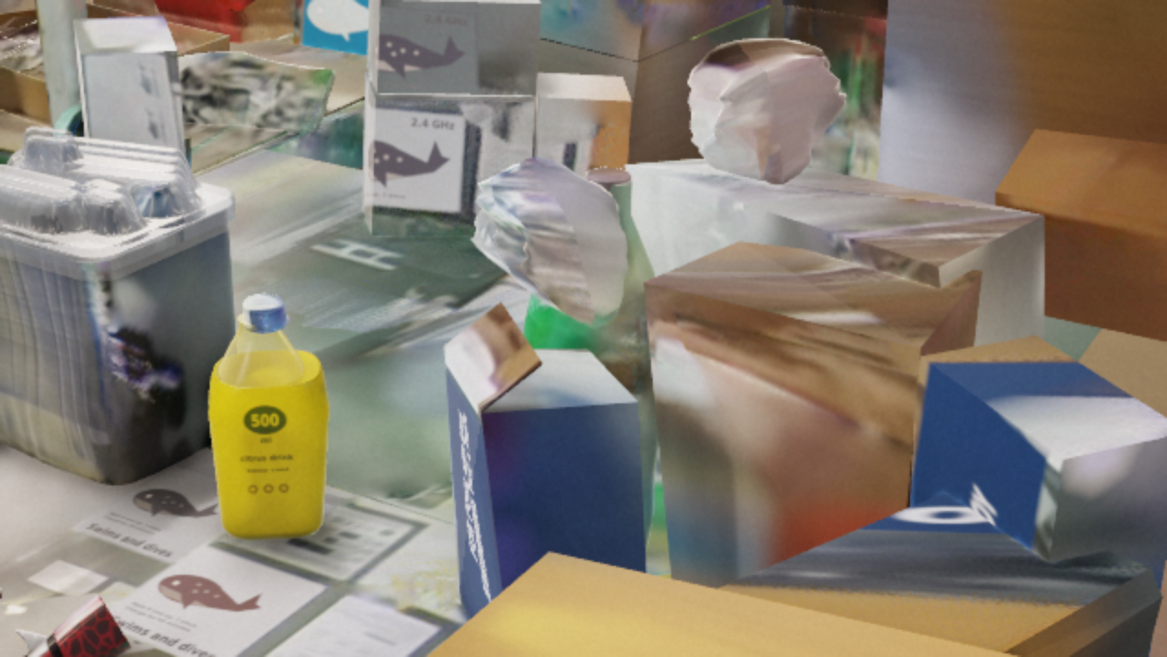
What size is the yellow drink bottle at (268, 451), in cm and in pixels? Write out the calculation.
True size ≈ 17.5 cm
Edges: (268, 332), (268, 538)
Apparent size = 538 - 332 = 206 px
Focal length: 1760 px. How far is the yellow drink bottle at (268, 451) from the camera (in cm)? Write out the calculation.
Depth = focal length * true size / apparent size = 1760 * 17.5 / 206 = 149.5 cm
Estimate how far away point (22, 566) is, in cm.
141.2
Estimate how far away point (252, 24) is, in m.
2.862
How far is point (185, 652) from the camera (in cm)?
130.8
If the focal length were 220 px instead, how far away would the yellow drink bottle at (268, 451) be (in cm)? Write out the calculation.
Depth = focal length * true size / apparent size = 220 * 17.5 / 206 = 18.7 cm
